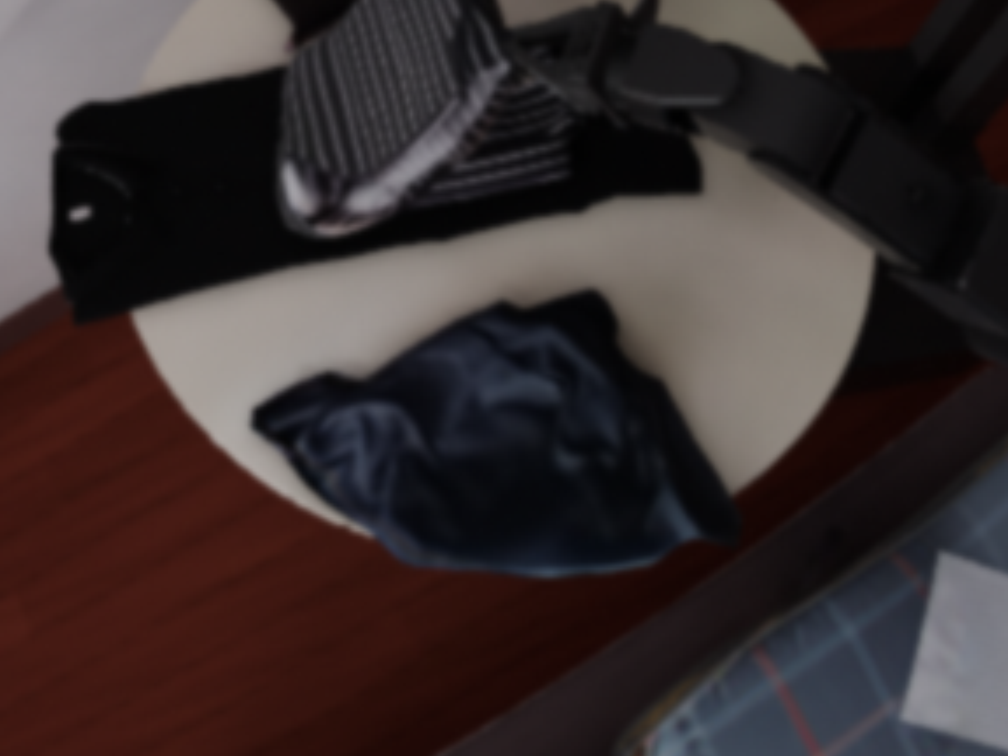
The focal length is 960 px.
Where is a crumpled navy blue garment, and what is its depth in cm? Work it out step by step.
Pixel: (456, 449)
Endpoints: (304, 485), (679, 413)
Size in pixels = √((679 - 304)² + (485 - 413)²) = 382 px
Physical size ≈ 35.0 cm
Distance = focal length × physical size / size in pixels = 960 × 35.0 / 382 = 88.0 cm
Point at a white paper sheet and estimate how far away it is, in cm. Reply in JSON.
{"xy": [988, 624], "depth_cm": 103.2}
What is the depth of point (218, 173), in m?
0.94
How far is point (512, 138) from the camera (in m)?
0.93
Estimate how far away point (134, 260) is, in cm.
90.1
